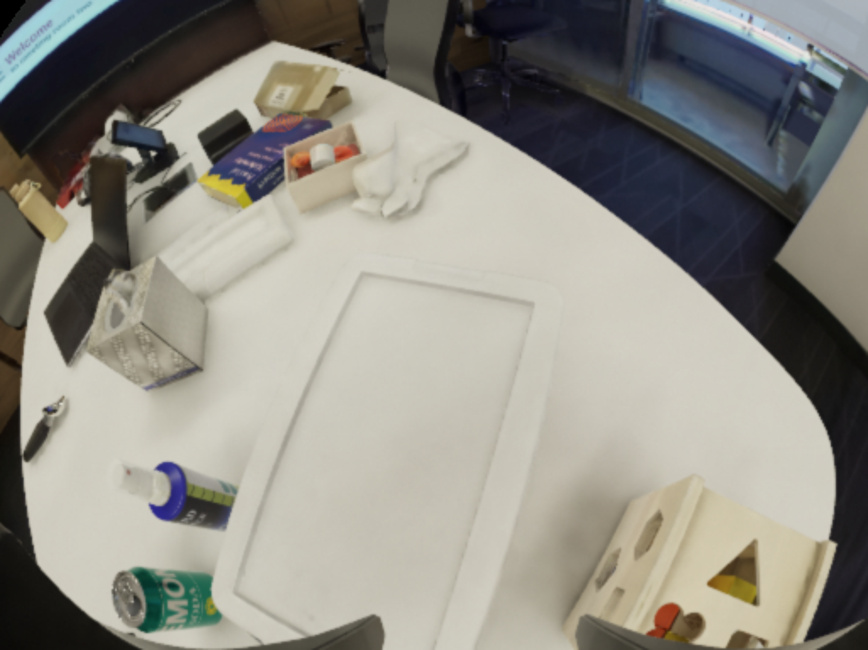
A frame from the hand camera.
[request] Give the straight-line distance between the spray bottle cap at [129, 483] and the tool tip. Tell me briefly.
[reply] Looks like 0.261 m.
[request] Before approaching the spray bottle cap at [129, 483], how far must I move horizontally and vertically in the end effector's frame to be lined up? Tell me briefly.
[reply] Move the gripper 0.246 m left and 0.029 m down.
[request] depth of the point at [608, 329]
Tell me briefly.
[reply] That's 0.430 m.
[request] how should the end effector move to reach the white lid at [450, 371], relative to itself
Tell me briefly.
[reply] Move 0.021 m left, 0.021 m up and 0.196 m forward.
